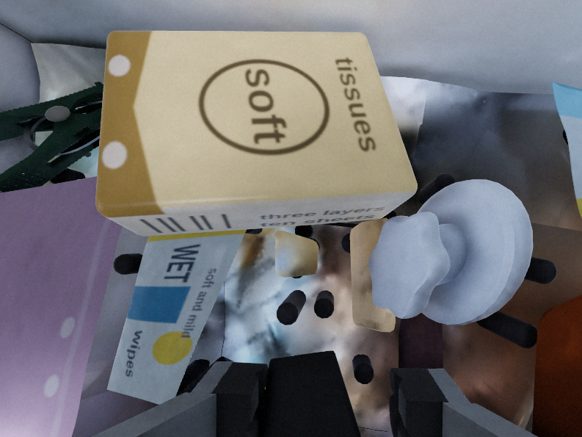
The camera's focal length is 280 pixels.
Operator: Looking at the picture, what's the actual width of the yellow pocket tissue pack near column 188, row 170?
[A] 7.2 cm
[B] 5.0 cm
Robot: A
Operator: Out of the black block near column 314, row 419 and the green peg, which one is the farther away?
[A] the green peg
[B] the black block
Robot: A
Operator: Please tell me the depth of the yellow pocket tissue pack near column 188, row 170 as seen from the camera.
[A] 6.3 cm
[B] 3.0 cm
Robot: A
